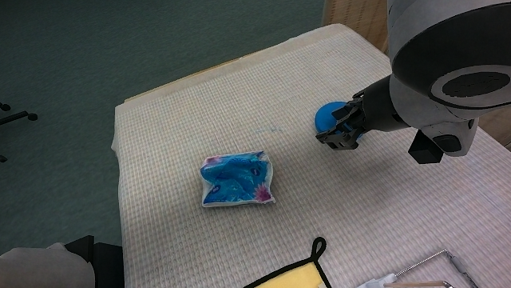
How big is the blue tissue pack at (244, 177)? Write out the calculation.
Real span ≈ 13.6 cm
Edge pixels: (202, 181), (272, 176)
Apparent span = √((272 - 202)² + (181 - 176)²) = 70 px
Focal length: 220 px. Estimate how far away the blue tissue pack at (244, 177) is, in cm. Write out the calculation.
Distance = focal length × real span / apparent span = 220 × 13.6 / 70 = 42.7 cm
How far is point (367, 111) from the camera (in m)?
0.300
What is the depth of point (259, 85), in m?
0.565
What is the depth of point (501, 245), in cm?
32.2
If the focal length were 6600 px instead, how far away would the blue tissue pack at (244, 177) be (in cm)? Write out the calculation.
Distance = focal length × real span / apparent span = 6600 × 13.6 / 70 = 1282.3 cm
